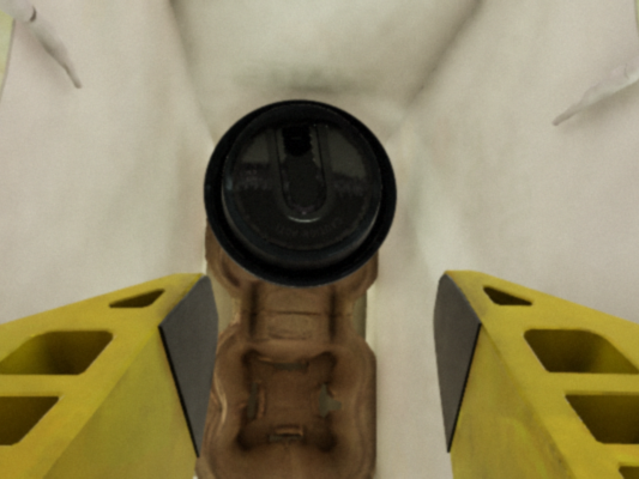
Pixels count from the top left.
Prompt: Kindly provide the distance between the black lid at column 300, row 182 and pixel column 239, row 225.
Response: Around 1.3 in, point to point.

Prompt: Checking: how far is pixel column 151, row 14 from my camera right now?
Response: Its depth is about 6.9 in.

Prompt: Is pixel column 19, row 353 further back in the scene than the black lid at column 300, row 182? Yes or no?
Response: No

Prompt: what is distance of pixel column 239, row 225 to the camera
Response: Somewhere near 8.9 in.

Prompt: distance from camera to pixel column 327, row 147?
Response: The depth is 9.3 in.

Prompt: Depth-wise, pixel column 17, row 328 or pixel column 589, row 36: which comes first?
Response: Pixel column 17, row 328 is nearer the lens.

